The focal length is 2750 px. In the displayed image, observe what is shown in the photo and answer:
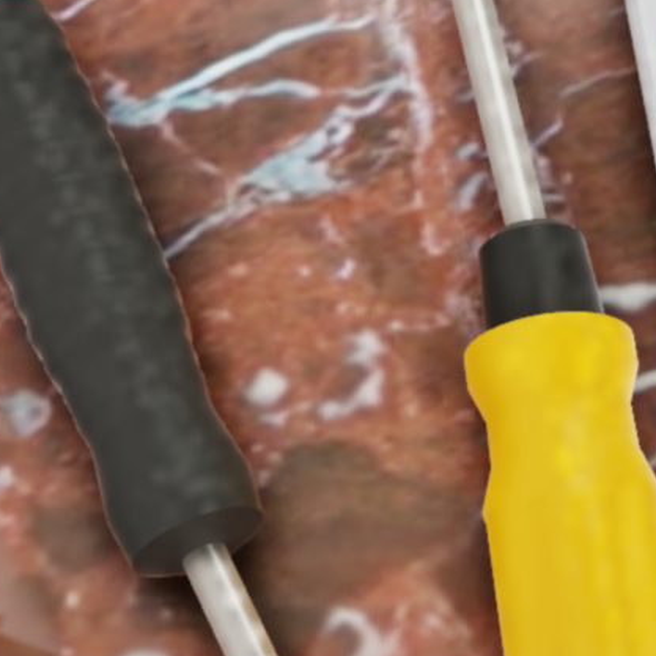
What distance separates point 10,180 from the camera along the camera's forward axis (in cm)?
33.1

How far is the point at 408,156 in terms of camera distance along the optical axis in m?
0.347

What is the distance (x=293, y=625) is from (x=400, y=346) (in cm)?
3.7

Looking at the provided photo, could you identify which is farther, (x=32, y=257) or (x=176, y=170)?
(x=176, y=170)

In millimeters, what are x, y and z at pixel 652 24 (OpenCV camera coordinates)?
(40, -38, 342)

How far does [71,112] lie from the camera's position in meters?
0.334

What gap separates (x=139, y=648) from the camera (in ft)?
1.068

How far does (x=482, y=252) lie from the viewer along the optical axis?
0.325 meters

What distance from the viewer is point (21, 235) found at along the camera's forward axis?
0.329 meters

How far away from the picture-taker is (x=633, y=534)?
0.997ft

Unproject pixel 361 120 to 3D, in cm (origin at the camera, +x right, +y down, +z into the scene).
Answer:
(0.4, -2.6, 35.0)

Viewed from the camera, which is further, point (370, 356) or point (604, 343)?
point (370, 356)

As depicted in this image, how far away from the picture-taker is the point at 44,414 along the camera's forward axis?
339mm

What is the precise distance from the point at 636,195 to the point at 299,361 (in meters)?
0.047

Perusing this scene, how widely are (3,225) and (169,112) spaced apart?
33mm
